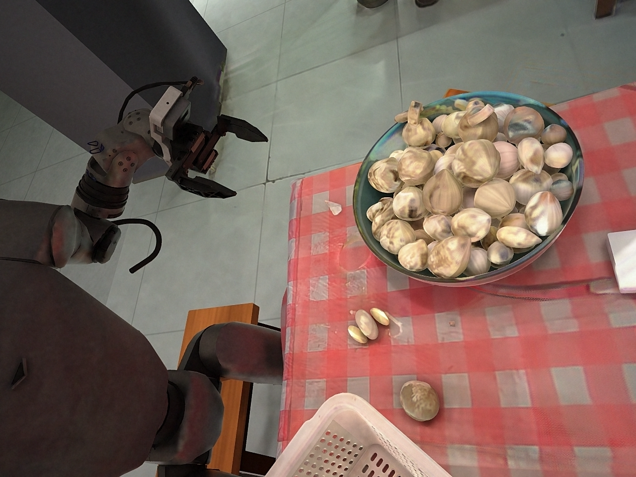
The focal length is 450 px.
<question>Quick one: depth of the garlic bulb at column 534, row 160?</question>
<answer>about 470 mm</answer>
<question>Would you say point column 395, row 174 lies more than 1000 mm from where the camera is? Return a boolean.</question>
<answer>false</answer>
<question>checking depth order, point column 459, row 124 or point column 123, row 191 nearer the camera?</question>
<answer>point column 459, row 124</answer>
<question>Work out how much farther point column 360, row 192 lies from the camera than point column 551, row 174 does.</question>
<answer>about 91 mm</answer>
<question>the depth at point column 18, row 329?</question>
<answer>about 394 mm</answer>
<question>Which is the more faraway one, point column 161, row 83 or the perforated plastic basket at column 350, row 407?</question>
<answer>point column 161, row 83</answer>
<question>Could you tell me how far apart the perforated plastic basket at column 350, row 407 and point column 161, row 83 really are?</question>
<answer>about 504 mm</answer>
